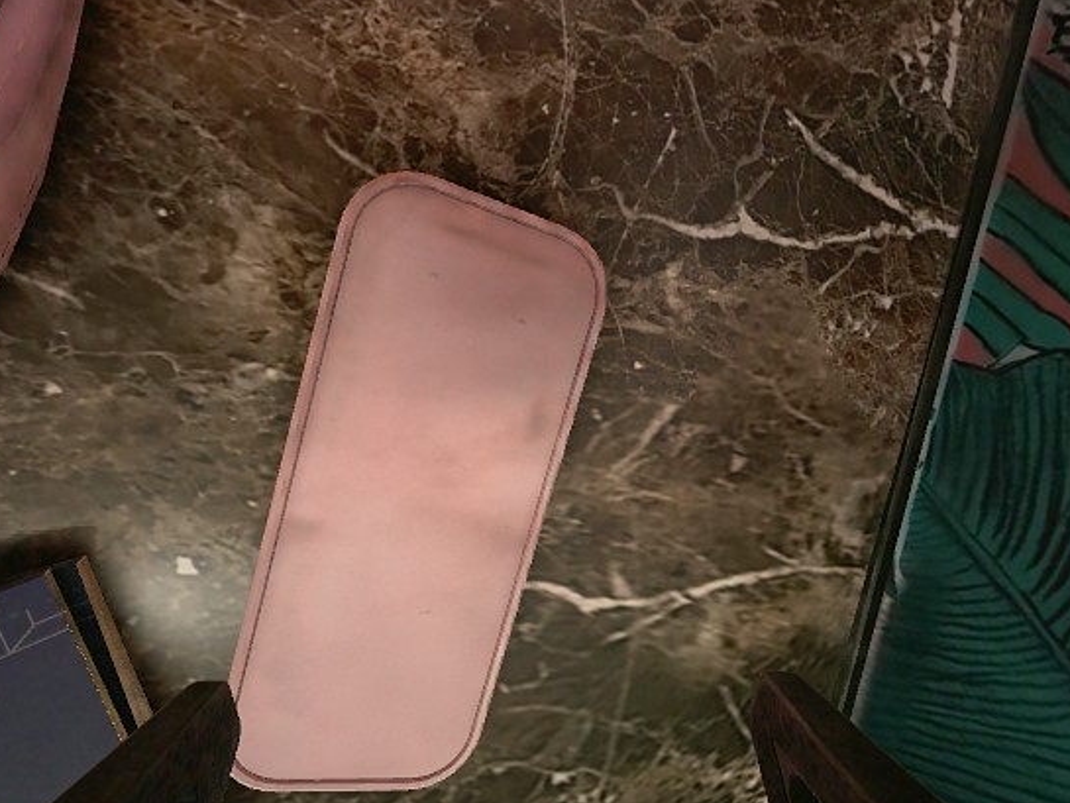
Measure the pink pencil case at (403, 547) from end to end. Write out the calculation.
True size ≈ 20.3 cm
Endpoints: (344, 791), (488, 198)
Size in the image = √((488 - 344)² + (791 - 198)²) = 610 px
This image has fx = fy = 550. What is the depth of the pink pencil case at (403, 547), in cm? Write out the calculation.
Distance from the camera = focal length × true size / size in the image = 550 × 20.3 / 610 = 18.3 cm
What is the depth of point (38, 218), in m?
0.157
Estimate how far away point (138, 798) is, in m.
0.069
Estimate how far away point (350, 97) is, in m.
0.176
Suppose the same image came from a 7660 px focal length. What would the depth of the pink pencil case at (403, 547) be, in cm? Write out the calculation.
Distance from the camera = focal length × true size / size in the image = 7660 × 20.3 / 610 = 254.9 cm
